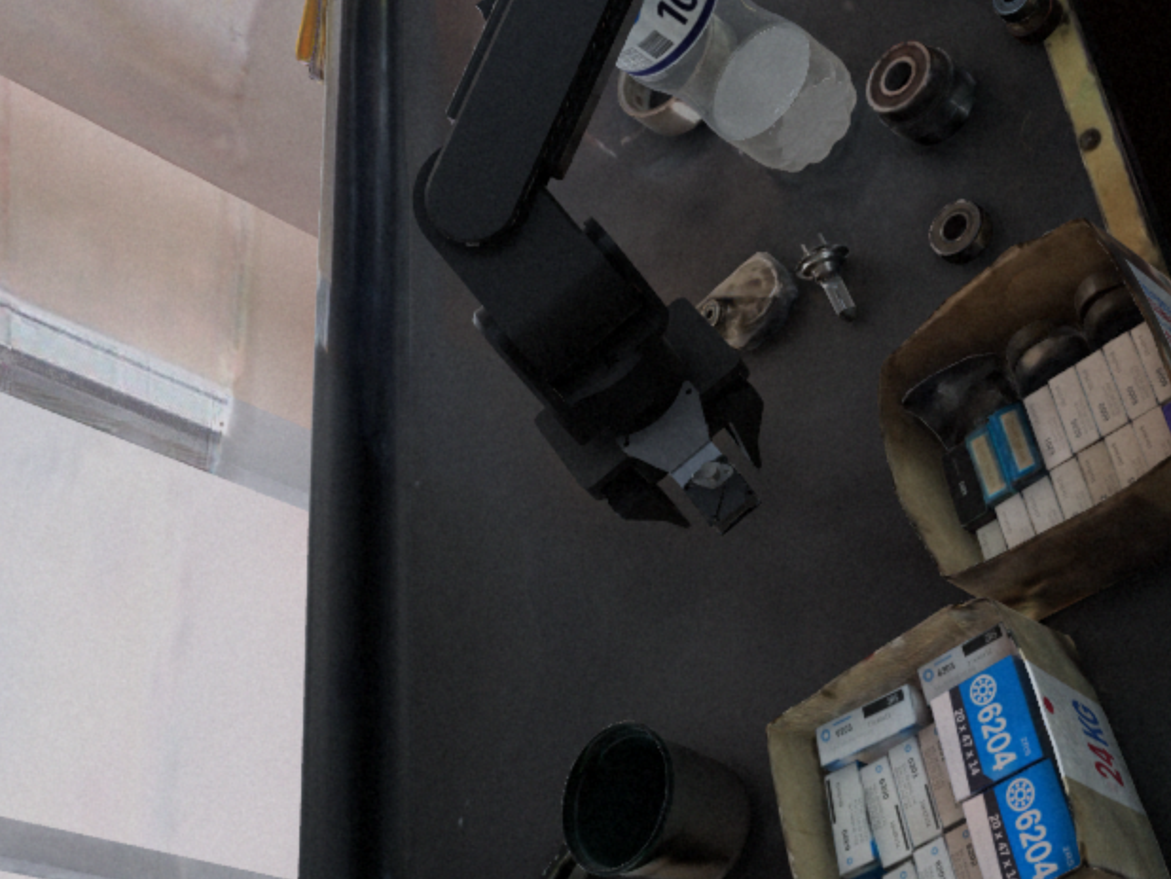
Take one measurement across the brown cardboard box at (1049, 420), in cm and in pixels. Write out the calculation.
Physical span ≈ 15.7 cm
Endpoints: (979, 273), (1125, 578)
Span in the image = √((1125 - 979)² + (578 - 273)²) = 338 px
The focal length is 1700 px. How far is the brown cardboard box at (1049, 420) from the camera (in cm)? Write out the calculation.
Distance from the camera = focal length × physical span / span in the image = 1700 × 15.7 / 338 = 79.0 cm
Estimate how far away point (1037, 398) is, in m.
0.805
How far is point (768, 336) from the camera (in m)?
1.010
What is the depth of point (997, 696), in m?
0.726
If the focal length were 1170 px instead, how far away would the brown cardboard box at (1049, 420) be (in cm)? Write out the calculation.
Distance from the camera = focal length × physical span / span in the image = 1170 × 15.7 / 338 = 54.3 cm
